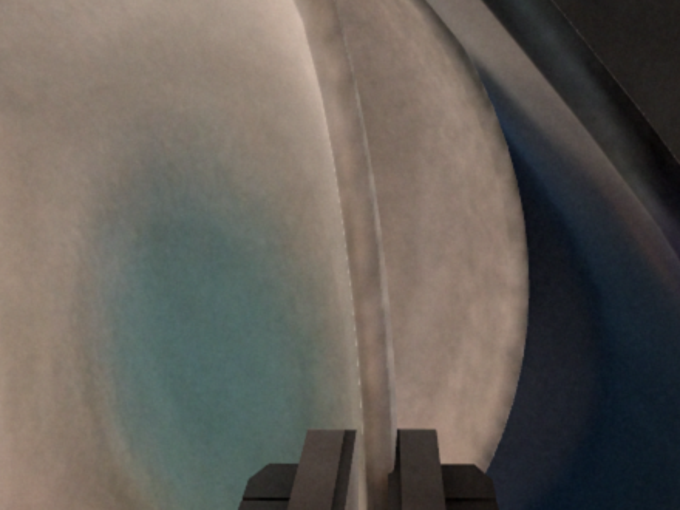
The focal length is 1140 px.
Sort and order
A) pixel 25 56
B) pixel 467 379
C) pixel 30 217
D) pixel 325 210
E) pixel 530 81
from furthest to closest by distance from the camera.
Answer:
pixel 467 379
pixel 30 217
pixel 25 56
pixel 530 81
pixel 325 210

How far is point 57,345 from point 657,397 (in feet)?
0.43

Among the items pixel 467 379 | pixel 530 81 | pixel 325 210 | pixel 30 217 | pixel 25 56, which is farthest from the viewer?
pixel 467 379

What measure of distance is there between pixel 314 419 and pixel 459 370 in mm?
87

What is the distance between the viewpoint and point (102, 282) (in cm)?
23.4

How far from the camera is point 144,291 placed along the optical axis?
0.22 metres

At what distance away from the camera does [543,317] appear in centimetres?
29.1

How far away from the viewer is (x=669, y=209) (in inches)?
7.31

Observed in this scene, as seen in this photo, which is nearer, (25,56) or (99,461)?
(25,56)

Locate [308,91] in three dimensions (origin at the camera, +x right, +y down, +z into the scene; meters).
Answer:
(-0.004, -0.022, 0.156)

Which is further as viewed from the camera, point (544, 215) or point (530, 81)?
point (544, 215)

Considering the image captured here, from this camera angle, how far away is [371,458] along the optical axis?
0.454ft

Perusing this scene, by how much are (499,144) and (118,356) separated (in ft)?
0.29

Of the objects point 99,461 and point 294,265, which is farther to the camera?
point 99,461

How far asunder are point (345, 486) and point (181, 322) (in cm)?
8.6

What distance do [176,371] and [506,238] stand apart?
2.97 inches

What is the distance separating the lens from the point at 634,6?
0.27 meters

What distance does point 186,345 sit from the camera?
21.5 cm

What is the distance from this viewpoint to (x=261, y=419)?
0.20 m

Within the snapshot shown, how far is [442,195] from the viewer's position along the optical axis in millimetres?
266

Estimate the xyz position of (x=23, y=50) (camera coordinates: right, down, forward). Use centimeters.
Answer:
(-6.1, -4.0, 22.2)

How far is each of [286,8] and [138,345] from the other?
10.6 centimetres

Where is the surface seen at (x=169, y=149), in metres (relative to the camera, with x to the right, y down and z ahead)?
(-0.031, -0.019, 0.207)
